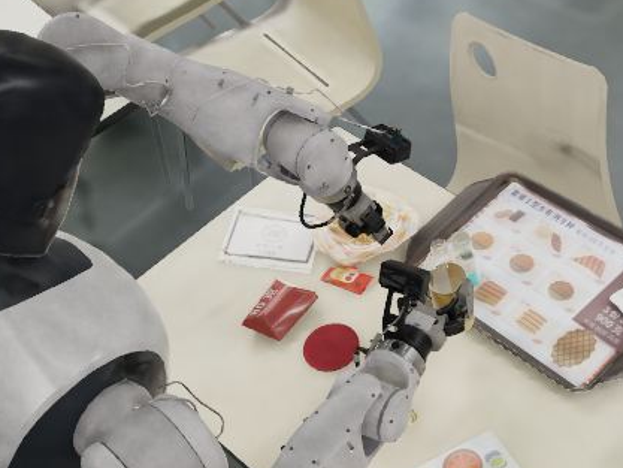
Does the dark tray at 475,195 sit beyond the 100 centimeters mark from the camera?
yes
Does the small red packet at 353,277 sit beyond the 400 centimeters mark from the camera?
no
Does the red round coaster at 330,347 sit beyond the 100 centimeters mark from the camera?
yes
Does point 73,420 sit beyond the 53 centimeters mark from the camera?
yes
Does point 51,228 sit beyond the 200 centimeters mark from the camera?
no
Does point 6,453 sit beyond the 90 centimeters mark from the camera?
yes
